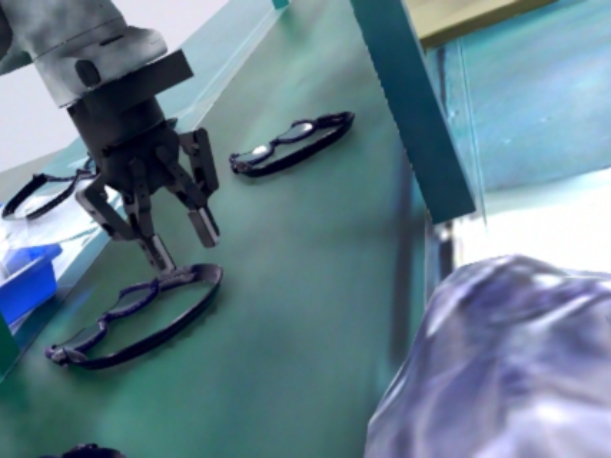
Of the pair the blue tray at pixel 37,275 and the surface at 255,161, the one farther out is the surface at 255,161.
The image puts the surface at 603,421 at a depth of 37.6 centimetres.
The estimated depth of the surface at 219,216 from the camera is 111.8 centimetres.
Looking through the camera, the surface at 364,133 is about 120.4 centimetres away.
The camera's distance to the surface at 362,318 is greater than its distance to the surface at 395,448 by 32.0 centimetres.
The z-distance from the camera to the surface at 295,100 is 153.9 centimetres.
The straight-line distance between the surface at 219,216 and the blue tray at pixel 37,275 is 20.4 centimetres.
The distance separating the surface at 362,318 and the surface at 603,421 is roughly 36.3 centimetres.
